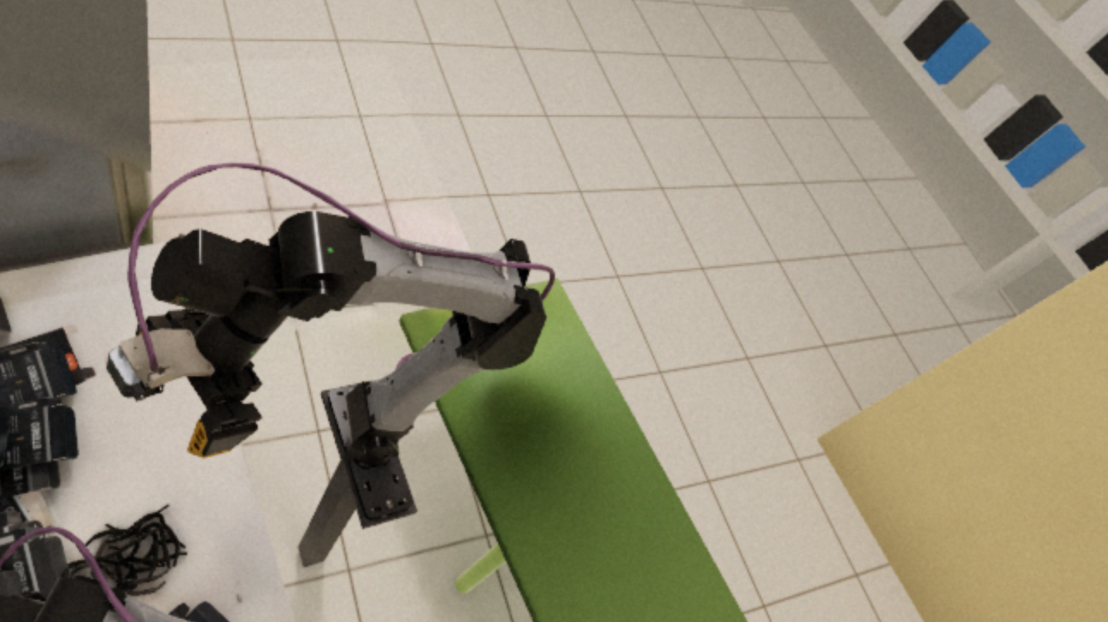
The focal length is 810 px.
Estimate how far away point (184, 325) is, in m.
0.788
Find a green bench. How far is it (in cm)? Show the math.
Location: (586, 473)
Endpoints: (472, 564), (659, 460)
Apparent span = sqrt((659 - 472)^2 + (564 - 460)^2) = 214 px
Actual span: about 40.4 cm
Distance = focal length * actual span / apparent span = 810 * 40.4 / 214 = 152.9 cm
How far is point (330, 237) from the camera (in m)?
0.711
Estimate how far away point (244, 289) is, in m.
0.712
